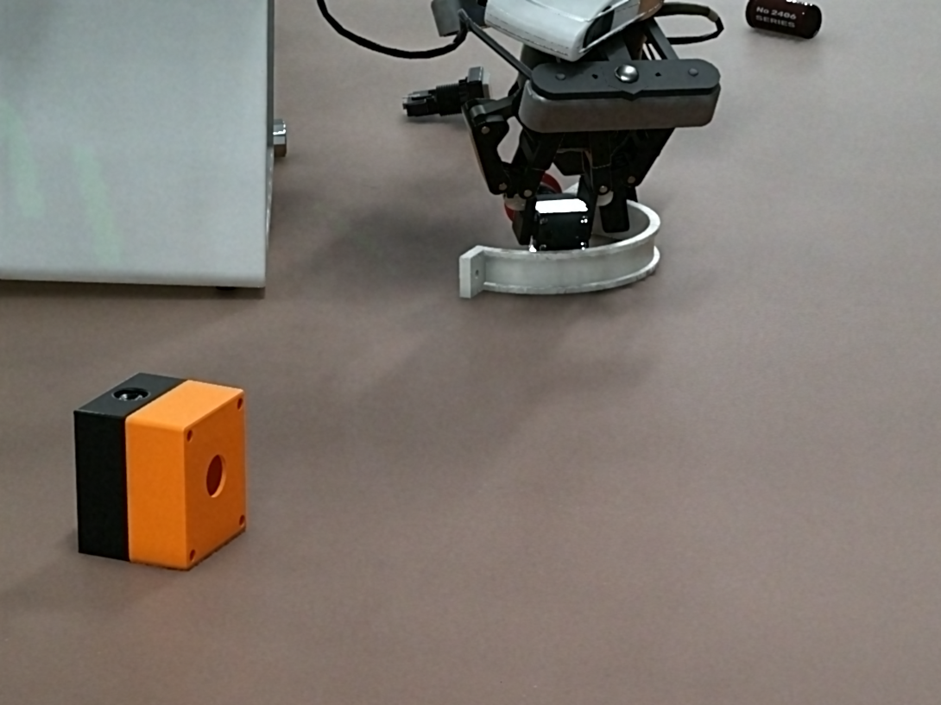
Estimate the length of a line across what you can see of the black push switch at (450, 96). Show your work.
Real size: about 6.7 cm
Edge pixels: (407, 115), (490, 80)
Size in pixels = sqrt((490 - 407)^2 + (115 - 80)^2) = 90 px
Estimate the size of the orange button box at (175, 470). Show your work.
Real size: about 9.1 cm
Edge pixels: (75, 472), (245, 469)
Size in pixels = sqrt((245 - 75)^2 + (472 - 469)^2) = 170 px
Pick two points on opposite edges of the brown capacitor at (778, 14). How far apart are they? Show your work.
Real size: about 6.5 cm
Edge pixels: (745, 8), (821, 24)
Size in pixels = sqrt((821 - 745)^2 + (24 - 8)^2) = 78 px
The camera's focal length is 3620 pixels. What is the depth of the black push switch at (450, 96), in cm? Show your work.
Depth = focal length * real size / size in pixels = 3620 * 6.7 / 90 = 269.5 cm
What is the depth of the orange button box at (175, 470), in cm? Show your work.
Depth = focal length * real size / size in pixels = 3620 * 9.1 / 170 = 193.8 cm
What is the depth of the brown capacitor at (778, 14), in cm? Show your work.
Depth = focal length * real size / size in pixels = 3620 * 6.5 / 78 = 301.7 cm
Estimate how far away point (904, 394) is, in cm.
214.1
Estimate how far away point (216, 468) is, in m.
1.910
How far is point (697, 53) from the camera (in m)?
2.937
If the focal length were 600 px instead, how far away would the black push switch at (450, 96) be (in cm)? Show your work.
Depth = focal length * real size / size in pixels = 600 * 6.7 / 90 = 44.7 cm
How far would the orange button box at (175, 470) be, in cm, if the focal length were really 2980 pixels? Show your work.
Depth = focal length * real size / size in pixels = 2980 * 9.1 / 170 = 159.5 cm
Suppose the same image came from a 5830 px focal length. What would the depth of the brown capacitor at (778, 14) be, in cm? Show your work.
Depth = focal length * real size / size in pixels = 5830 * 6.5 / 78 = 485.8 cm
